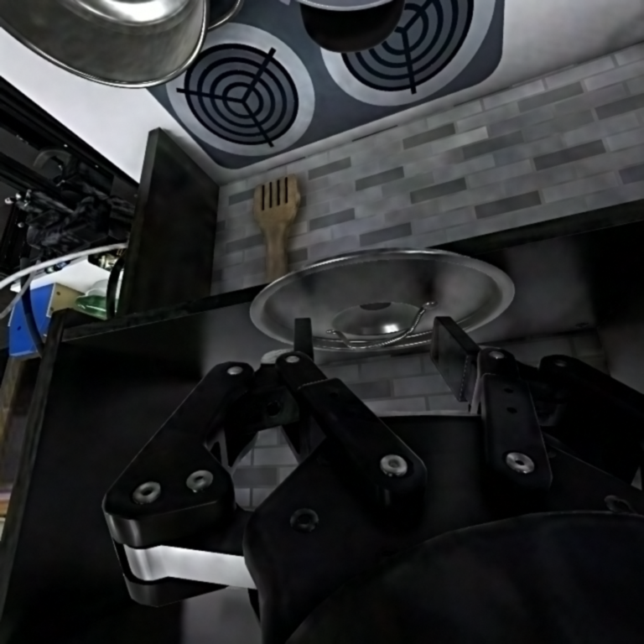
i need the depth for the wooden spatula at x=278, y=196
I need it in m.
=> 0.347
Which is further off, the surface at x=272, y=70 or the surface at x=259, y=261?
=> surface at x=259, y=261
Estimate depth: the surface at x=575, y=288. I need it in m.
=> 0.172
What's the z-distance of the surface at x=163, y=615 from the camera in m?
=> 0.216
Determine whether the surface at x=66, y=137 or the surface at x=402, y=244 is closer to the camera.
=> surface at x=402, y=244
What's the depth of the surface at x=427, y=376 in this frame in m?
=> 0.257
